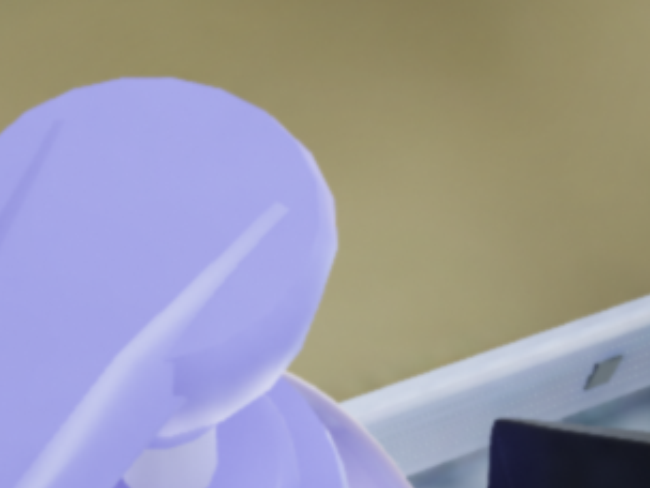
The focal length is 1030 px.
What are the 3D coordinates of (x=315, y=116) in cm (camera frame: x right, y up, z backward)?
(-0.3, 3.2, -26.3)

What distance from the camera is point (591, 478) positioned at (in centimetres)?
7.0

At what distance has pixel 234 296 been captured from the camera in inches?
2.06

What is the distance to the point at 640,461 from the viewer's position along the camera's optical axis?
63 millimetres

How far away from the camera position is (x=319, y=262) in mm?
55

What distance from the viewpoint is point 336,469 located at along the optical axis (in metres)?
0.09

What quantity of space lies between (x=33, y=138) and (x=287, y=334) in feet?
0.06

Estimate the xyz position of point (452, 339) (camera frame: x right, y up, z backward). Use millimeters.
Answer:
(27, -20, -227)

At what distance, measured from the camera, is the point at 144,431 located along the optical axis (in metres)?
0.05

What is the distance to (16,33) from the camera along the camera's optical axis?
27.4 cm

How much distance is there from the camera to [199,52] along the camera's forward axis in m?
0.27

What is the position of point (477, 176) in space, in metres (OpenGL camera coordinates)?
(0.037, 0.017, -0.255)

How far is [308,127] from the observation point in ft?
0.86
